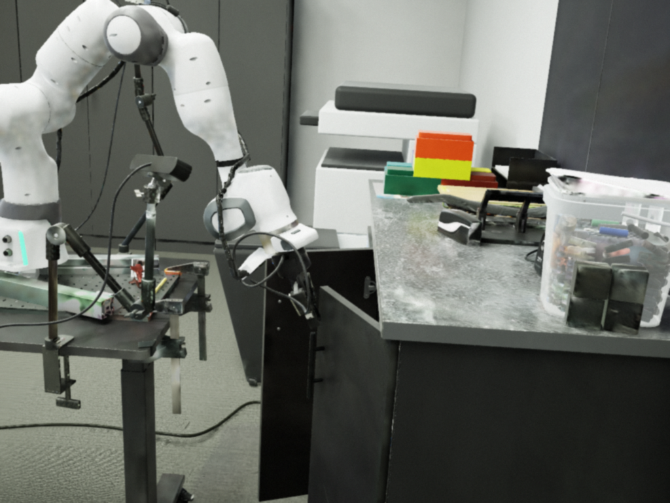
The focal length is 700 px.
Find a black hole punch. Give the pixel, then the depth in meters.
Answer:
(529,235), 1.884 meters

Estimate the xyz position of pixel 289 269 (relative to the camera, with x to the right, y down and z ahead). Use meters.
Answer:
(-0.094, 0.037, 1.446)

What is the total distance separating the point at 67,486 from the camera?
2144 millimetres

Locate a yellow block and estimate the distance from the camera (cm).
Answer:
(445,171), 235.4 cm

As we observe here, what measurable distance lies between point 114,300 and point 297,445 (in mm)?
746

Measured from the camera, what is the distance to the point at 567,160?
225.9 cm

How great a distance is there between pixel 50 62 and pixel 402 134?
172.2 centimetres

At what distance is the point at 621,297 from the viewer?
4.105 ft

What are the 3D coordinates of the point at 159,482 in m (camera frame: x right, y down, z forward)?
(-0.508, 0.667, 2.031)

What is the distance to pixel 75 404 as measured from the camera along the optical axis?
1.370 m

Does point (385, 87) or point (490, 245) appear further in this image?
point (385, 87)

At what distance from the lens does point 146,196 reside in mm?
1190

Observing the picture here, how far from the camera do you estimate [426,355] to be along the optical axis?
1.287 metres

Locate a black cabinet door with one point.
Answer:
(341, 386)

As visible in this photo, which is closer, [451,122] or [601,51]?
[601,51]

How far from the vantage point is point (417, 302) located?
136.4cm

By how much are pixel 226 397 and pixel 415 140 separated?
4.033 feet

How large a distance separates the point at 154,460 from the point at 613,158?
4.661 ft

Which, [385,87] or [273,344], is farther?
[385,87]

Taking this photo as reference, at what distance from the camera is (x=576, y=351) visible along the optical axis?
1.265 metres
